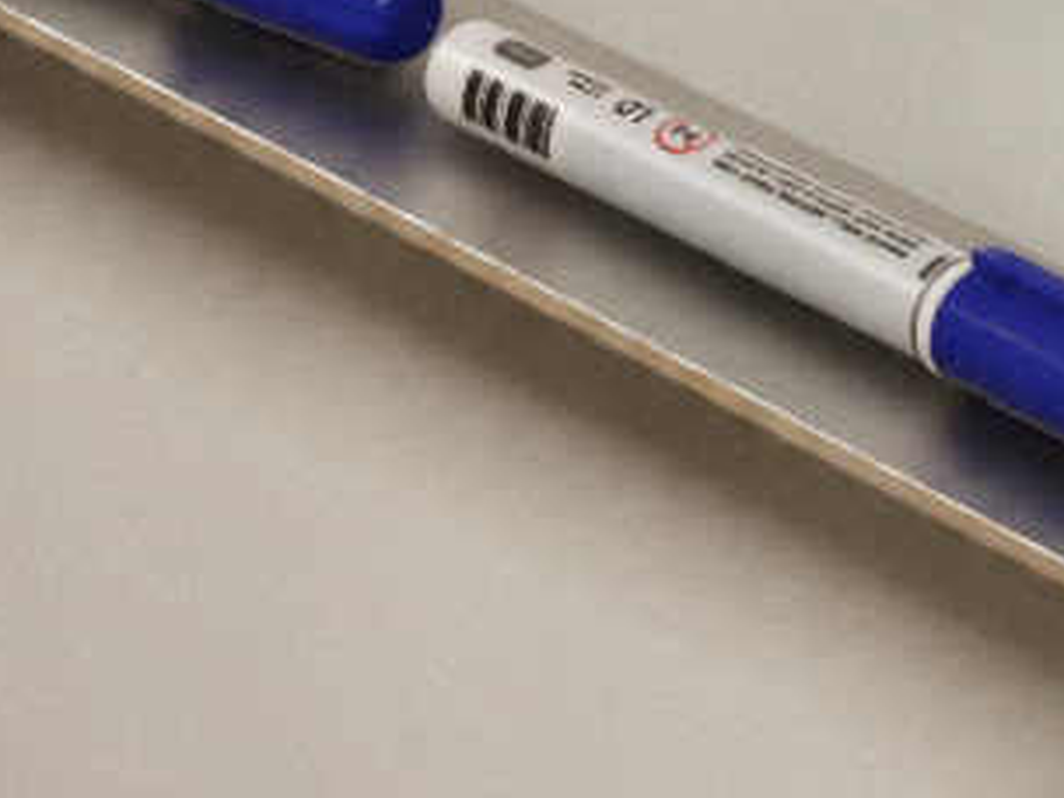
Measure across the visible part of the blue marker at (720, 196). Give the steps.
True size ≈ 1.5 cm
Opposite edges: (694, 248), (746, 147)
Size in the image = √((746 − 694)² + (248 − 147)²) = 114 px
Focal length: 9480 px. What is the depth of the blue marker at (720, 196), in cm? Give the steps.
Depth = focal length × true size / size in the image = 9480 × 1.5 / 114 = 124.7 cm
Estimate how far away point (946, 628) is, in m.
1.294
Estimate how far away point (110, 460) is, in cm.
142.7
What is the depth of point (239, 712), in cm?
141.9
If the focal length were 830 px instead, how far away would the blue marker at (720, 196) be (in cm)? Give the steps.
Depth = focal length × true size / size in the image = 830 × 1.5 / 114 = 10.9 cm
